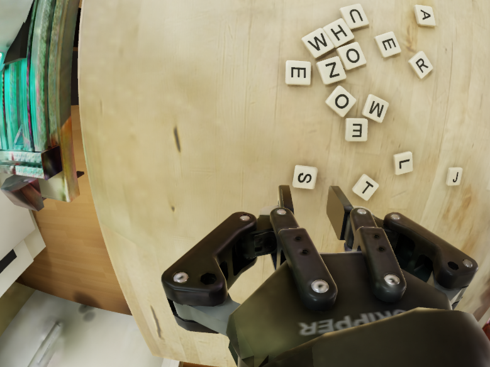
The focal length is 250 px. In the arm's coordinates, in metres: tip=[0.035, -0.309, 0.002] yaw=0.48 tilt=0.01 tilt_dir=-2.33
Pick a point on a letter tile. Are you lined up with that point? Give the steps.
Letter tile: pixel (361, 188)
Spot straight below the gripper: (301, 180)
Offset right in the image ~ 0.055 m
Offset up in the image ~ -0.006 m
Image right, in the arm's axes = (cos(yaw), sin(yaw)) = (cos(0.48), sin(0.48)) = (0.887, 0.462)
Image up, in the arm's axes = (-sin(yaw), cos(yaw)) = (-0.462, 0.887)
Move = offset right * image right + offset up * image up = 0.055 * (0.887, 0.462) + (-0.006) * (-0.462, 0.887) = (0.052, 0.020) m
Goal = tip + move = (0.035, -0.309) + (0.052, 0.020) = (0.087, -0.289) m
Length of the move = sqrt(0.052**2 + 0.020**2) = 0.056 m
Lined up (within 0.02 m)? 0.056 >= 0.02, so no
